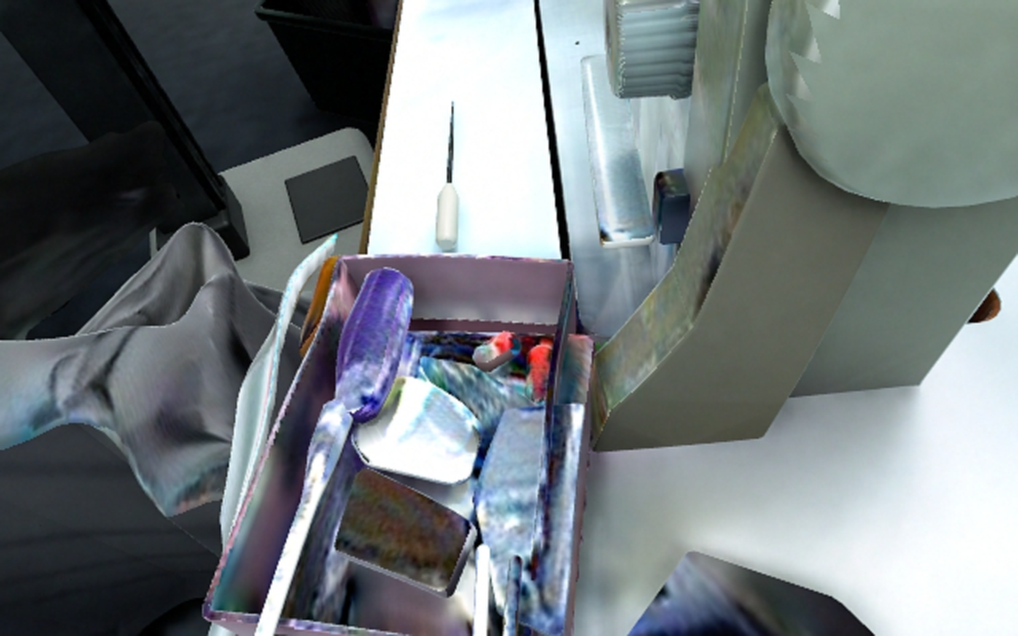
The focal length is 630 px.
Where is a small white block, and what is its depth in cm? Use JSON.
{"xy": [411, 430], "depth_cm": 22.3}
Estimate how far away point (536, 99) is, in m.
0.41
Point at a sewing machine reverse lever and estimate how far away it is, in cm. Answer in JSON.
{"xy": [616, 215], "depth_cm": 21.6}
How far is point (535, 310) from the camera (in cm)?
28.4
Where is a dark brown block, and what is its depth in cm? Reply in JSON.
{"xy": [393, 546], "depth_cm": 18.8}
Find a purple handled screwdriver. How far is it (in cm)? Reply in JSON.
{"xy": [360, 398], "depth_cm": 21.8}
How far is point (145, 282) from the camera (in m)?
0.47
